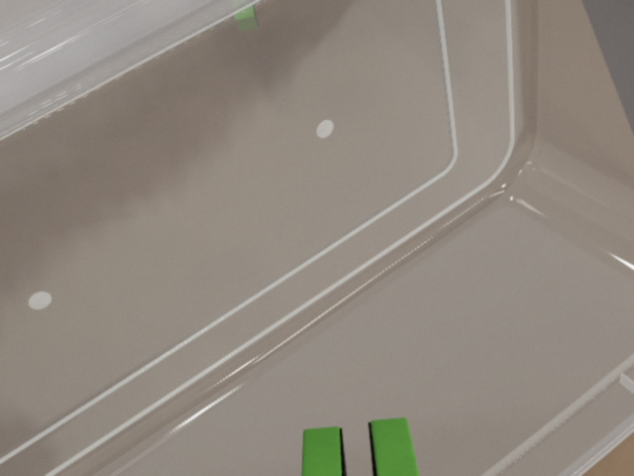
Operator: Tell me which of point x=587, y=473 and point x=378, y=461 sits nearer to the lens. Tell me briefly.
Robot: Looks like point x=378, y=461.
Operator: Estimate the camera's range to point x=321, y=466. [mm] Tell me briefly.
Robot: 143 millimetres, roughly.
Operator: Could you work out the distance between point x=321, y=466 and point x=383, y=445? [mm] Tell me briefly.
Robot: About 14 millimetres apart.
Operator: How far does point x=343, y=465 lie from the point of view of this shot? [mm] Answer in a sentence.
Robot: The depth is 143 millimetres.
